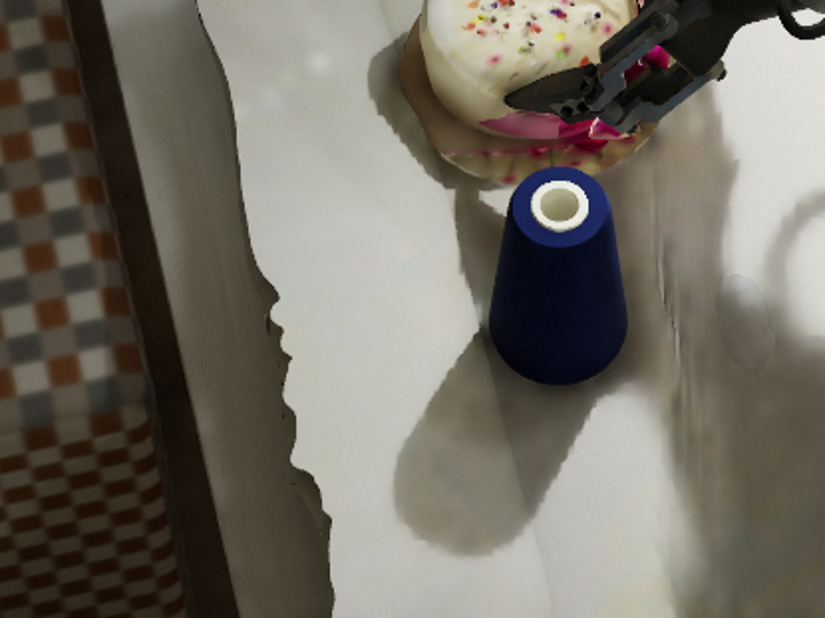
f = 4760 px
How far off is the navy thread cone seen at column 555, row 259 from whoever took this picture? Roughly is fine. About 2.0 m.
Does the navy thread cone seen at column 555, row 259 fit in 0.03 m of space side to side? No
